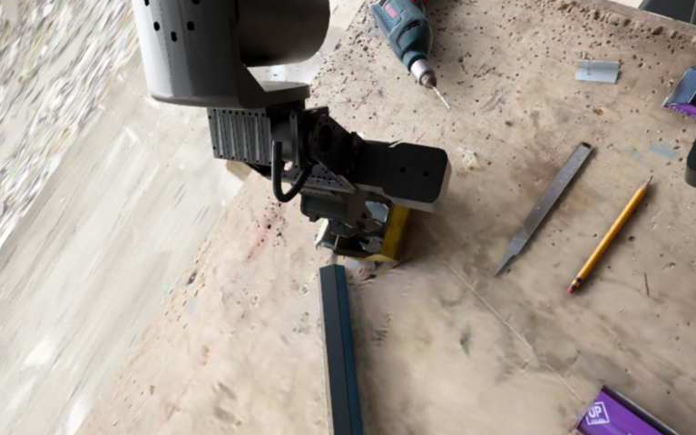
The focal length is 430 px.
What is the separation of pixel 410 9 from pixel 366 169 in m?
0.365

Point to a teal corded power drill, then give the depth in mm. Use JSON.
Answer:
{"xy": [402, 24], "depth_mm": 602}

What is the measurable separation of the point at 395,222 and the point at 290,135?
10.46 inches

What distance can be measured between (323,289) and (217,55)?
39.1cm

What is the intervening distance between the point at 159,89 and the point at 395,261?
1.201ft

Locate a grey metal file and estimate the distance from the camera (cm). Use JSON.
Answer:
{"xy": [537, 211], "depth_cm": 49.2}

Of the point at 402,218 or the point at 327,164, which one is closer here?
the point at 327,164

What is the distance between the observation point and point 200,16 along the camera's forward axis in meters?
0.254

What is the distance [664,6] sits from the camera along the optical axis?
96.2 centimetres

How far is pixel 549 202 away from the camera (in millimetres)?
487

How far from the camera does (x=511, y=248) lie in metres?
0.498

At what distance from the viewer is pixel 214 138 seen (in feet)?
1.156

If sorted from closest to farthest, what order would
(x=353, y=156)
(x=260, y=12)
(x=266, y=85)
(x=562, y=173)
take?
1. (x=260, y=12)
2. (x=266, y=85)
3. (x=353, y=156)
4. (x=562, y=173)

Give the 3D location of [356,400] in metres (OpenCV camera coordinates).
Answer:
(0.012, 0.230, 0.553)

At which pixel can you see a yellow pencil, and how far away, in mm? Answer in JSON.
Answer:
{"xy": [642, 192], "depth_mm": 435}

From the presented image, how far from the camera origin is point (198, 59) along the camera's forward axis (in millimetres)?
264

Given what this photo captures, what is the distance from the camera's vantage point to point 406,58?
60.0 centimetres

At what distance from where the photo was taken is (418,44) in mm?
594

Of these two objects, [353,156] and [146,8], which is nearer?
[146,8]

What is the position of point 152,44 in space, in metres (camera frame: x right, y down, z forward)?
(-0.119, -0.107, 0.279)
